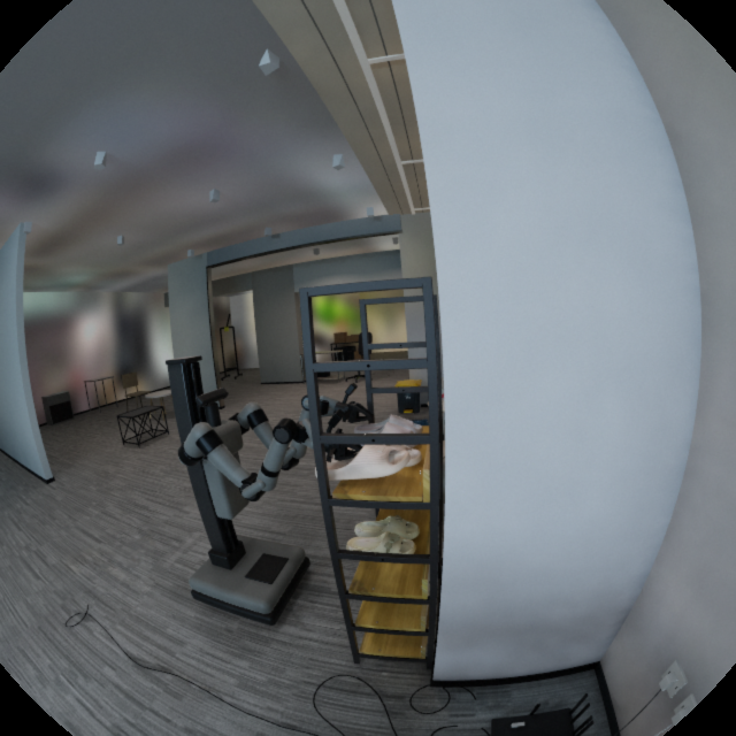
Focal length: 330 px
> Estimate the distance between the camera and the spot at pixel (465, 28). Answer in a sentence.
It's about 467 millimetres away.
> From this vantage point, how far off is the shoe rack at (401, 623)? Tell me briefly.
Approximately 869 millimetres.
> Compare the spot at pixel (277, 625) with the spot at pixel (564, 403): which one is closer to the camera? Answer in a sentence.
The spot at pixel (564, 403) is closest.
> Is the spot at pixel (531, 257) farther from the camera than the spot at pixel (265, 638)? Answer yes or no.
no
> How much distance lies between the spot at pixel (531, 257) and the shoe rack at (401, 623), point to point? Tell me briefly.
Estimated: 1154 millimetres.
> Taking depth into account, what's the distance between the spot at pixel (465, 28) and the spot at pixel (558, 322)? Answer in a sentence.
They're about 782 millimetres apart.
> What's the camera's distance to the spot at pixel (638, 274)? Tell me briefly.
Close to 496 millimetres.
> Are the camera and the spot at pixel (558, 322) less than 270 millimetres apart? Answer yes or no.
no
